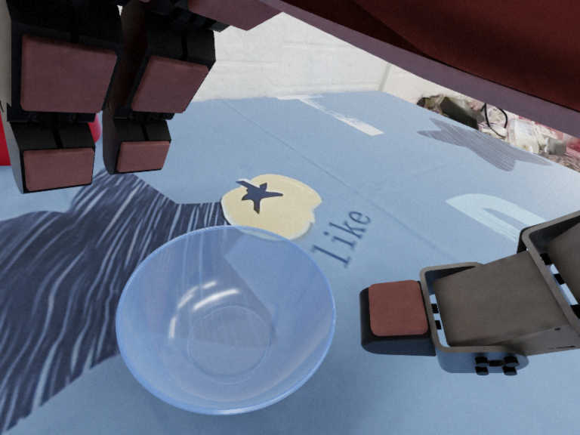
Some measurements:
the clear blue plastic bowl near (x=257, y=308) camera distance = 176 mm
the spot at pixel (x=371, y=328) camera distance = 111 mm
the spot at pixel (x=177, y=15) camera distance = 99 mm
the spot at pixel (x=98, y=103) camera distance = 109 mm
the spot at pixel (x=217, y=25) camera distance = 108 mm
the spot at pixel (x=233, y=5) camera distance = 84 mm
